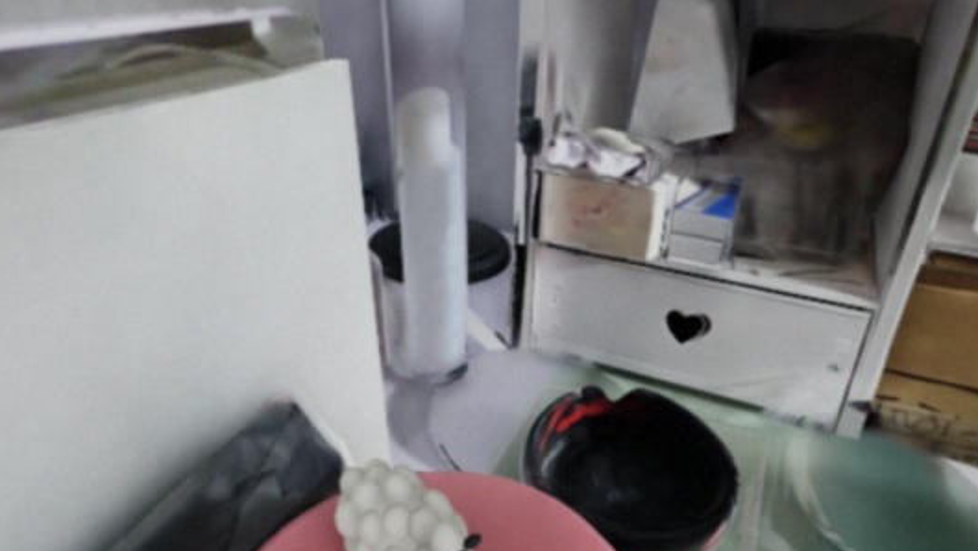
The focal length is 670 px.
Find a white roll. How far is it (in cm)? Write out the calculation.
Pixel: (437, 98)
Edges: (395, 145), (465, 144)
Span in the image = sqrt((465 - 395)^2 + (145 - 144)^2) = 70 px
Actual span: about 3.7 cm
Distance = focal length * actual span / span in the image = 670 * 3.7 / 70 = 35.4 cm
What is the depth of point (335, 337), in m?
0.257
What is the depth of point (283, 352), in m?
0.232
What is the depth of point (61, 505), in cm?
16.8
